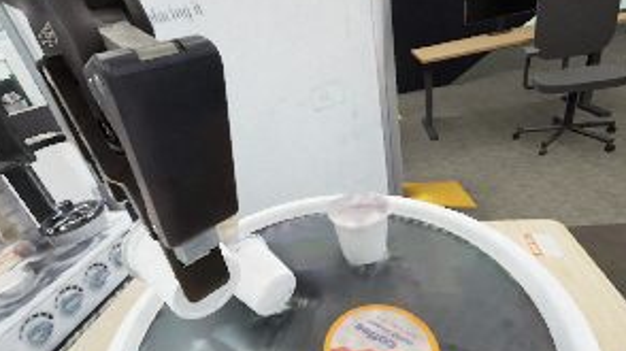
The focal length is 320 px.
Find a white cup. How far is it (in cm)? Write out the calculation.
Position in the image: (356, 235)
Endpoints: (358, 191), (358, 263)
Size in pixels = 263 - 191 = 72 px
Actual size ≈ 6.0 cm
Distance from the camera = focal length × actual size / size in pixels = 320 × 6.0 / 72 = 26.7 cm
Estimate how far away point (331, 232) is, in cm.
30.6
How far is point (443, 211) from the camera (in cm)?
27.8
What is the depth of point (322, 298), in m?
0.237
